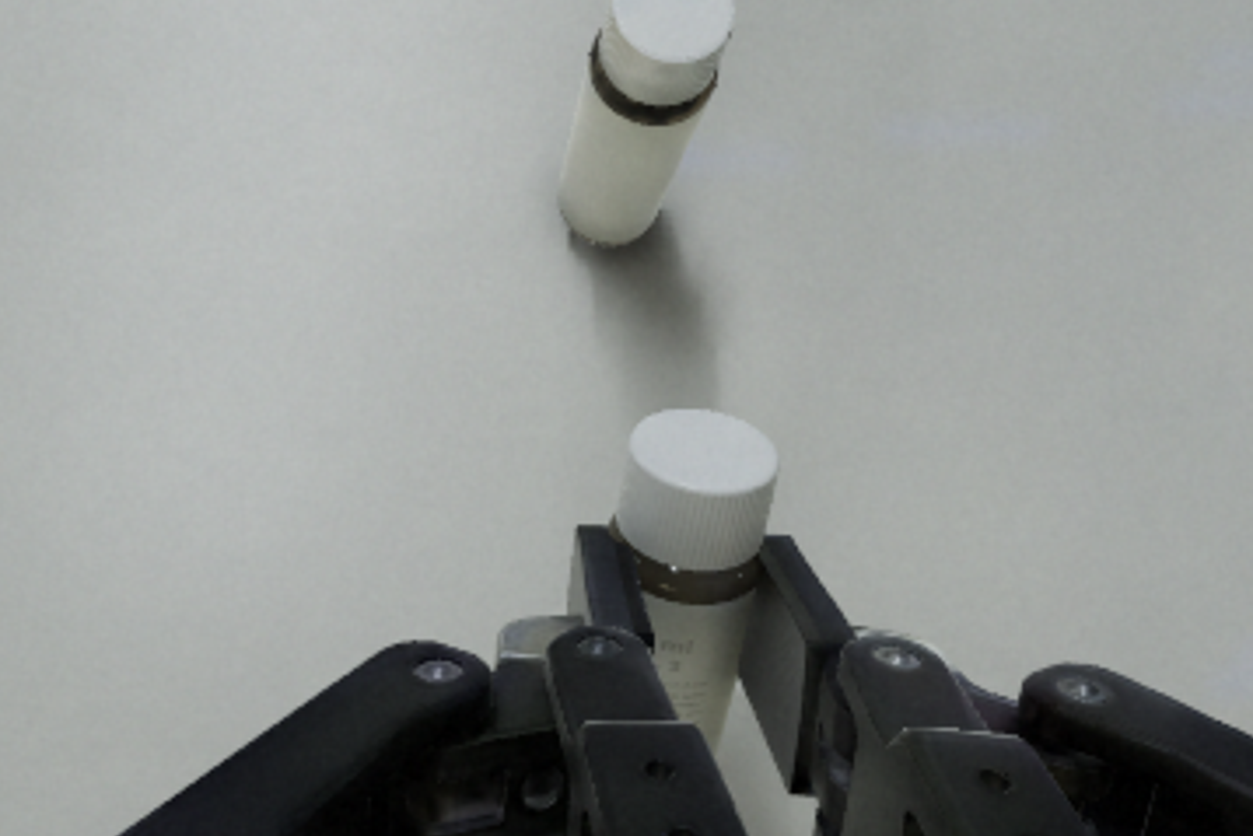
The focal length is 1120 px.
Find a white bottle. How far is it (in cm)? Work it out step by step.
Location: (635, 162)
Endpoints: (571, 127), (678, 166)
Apparent span = √((678 - 571)² + (166 - 127)²) = 114 px
Real span ≈ 2.3 cm
Depth = focal length × real span / apparent span = 1120 × 2.3 / 114 = 22.6 cm
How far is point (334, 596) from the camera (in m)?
0.243
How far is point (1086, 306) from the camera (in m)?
0.264
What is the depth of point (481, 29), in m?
0.270
